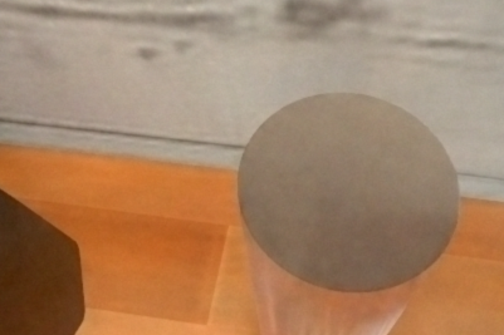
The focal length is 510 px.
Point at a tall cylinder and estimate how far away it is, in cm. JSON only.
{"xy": [376, 237], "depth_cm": 6.2}
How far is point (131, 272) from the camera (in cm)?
15.0
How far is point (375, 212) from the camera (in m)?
0.064
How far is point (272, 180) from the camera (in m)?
0.067
